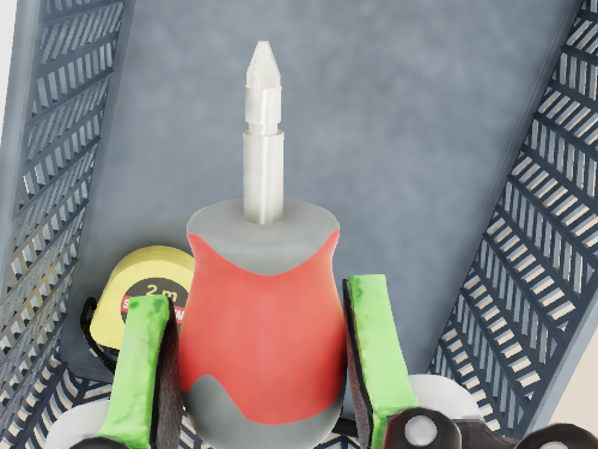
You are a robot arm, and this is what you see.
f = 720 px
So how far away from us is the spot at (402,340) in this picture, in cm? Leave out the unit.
41.4

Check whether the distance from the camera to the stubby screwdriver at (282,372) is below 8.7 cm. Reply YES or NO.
NO

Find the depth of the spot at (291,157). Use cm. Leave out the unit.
36.8

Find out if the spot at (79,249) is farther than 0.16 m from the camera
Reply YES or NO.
YES

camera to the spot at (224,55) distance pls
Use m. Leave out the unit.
0.346

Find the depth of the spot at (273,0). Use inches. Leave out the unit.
13.3

